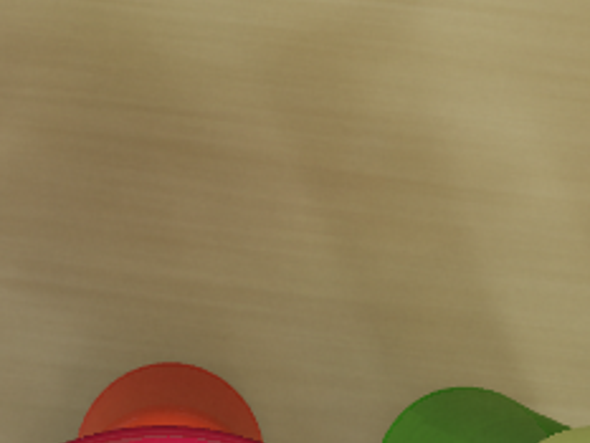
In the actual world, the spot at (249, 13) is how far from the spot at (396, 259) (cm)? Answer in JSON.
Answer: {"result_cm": 12.7}
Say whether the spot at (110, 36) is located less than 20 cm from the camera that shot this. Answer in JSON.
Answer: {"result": false}
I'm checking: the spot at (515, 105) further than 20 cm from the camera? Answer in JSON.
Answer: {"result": true}
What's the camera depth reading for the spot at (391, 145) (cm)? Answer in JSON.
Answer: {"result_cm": 30.1}
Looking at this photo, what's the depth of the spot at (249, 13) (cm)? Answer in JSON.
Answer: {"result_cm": 30.1}
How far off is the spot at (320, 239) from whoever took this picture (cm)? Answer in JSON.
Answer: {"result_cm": 28.7}
